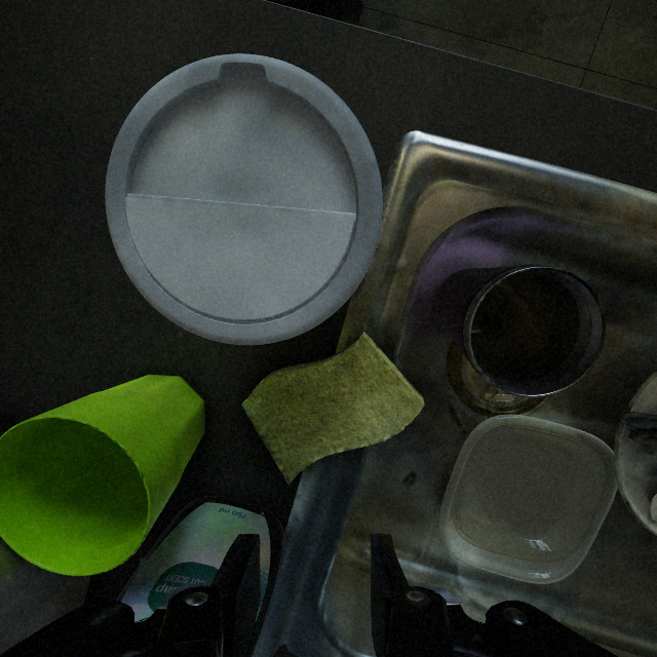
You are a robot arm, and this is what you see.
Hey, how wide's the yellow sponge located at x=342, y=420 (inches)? Somewhere near 3 inches.
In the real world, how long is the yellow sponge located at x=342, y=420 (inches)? It's 4 inches long.
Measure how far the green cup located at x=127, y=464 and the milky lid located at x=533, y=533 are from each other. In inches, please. roughly 15 inches
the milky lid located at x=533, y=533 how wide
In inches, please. That'd be about 6 inches.
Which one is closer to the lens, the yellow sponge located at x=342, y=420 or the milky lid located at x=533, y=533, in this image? The yellow sponge, it seems.
